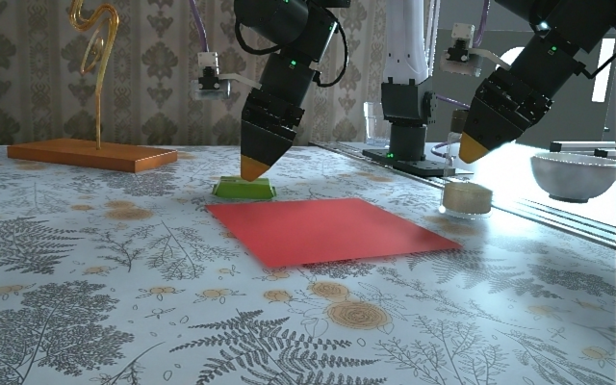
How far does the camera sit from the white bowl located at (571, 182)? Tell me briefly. It's 26.9 inches away.
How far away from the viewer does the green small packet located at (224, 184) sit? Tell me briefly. 24.5 inches from the camera.
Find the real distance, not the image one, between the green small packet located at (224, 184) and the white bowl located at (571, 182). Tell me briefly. I get 17.4 inches.
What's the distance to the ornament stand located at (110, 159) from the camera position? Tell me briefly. Maybe 29.1 inches.
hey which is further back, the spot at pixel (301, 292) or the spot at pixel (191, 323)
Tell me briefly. The farther one is the spot at pixel (301, 292).
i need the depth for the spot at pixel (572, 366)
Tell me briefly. Maybe 11.7 inches.
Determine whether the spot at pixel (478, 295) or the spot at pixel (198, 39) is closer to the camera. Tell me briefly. The spot at pixel (478, 295) is nearer the lens.
